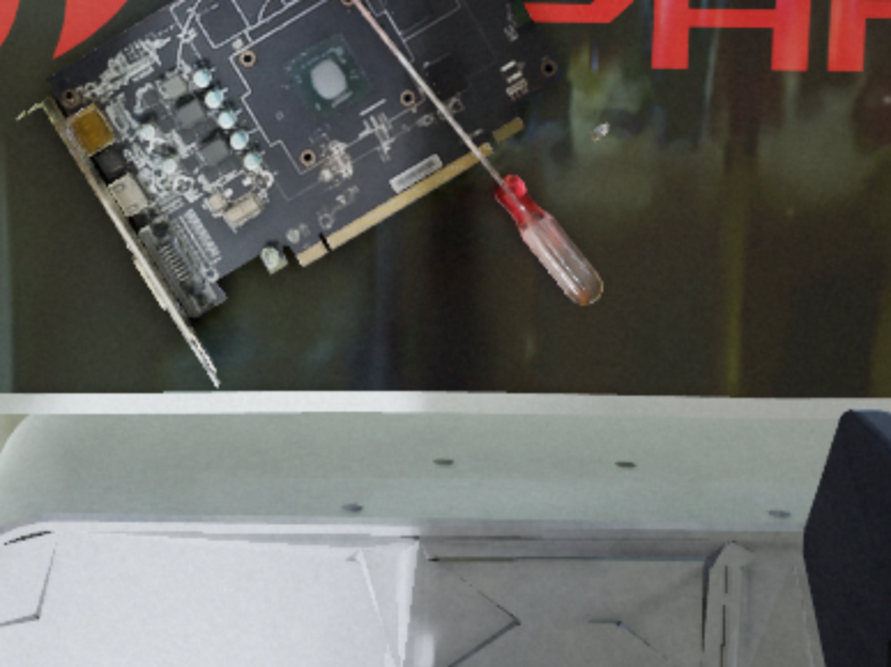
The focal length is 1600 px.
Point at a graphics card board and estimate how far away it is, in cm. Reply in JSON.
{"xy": [196, 111], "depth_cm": 59.7}
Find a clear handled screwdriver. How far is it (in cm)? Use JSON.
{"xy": [583, 272], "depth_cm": 60.8}
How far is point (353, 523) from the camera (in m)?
0.622
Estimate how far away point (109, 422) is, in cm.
75.0
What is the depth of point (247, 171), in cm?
60.8
